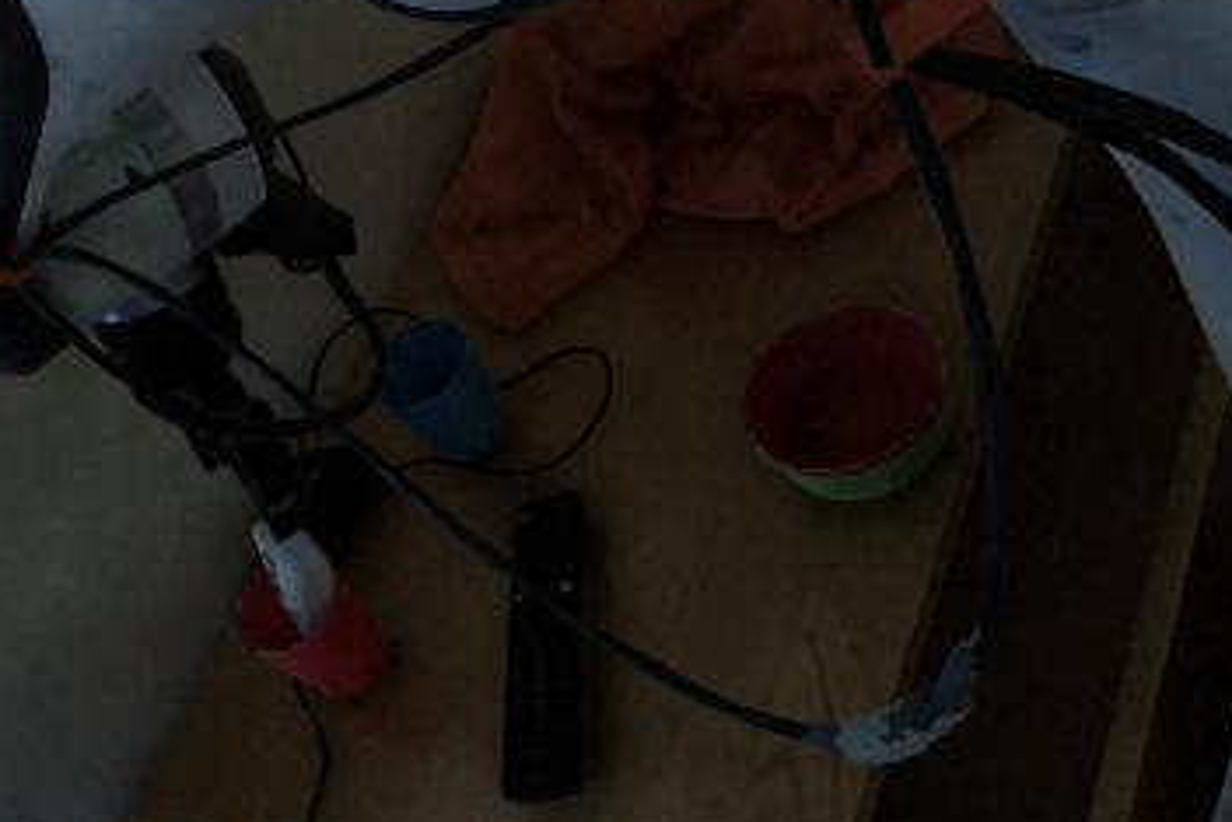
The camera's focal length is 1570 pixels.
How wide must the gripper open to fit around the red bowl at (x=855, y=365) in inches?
4.6 inches
